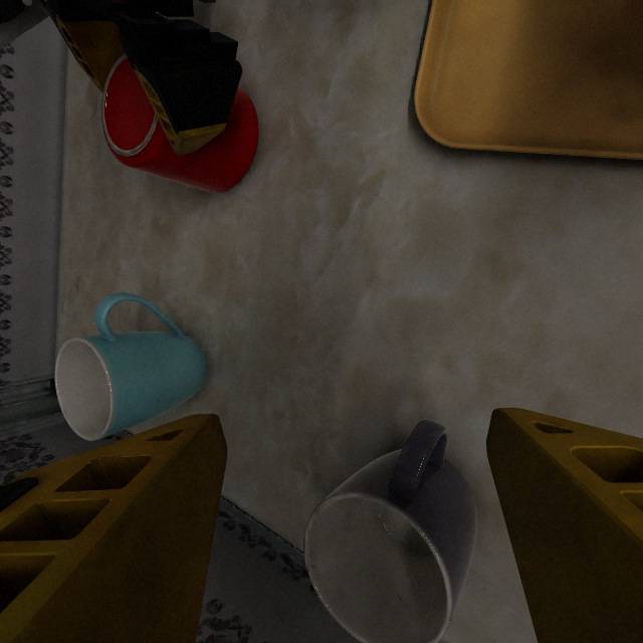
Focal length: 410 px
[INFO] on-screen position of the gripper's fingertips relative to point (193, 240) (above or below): Below.
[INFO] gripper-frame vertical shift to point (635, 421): Down by 9.2 cm.
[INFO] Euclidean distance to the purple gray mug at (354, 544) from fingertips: 22.2 cm.
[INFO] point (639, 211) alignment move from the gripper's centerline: Right by 15.2 cm; up by 0.8 cm.
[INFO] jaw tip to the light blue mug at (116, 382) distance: 26.6 cm.
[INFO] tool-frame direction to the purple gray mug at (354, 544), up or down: Down.
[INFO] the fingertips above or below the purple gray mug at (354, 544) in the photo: Above.
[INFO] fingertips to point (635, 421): 21.0 cm.
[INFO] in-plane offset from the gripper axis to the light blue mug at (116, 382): Left by 16.6 cm; down by 12.8 cm.
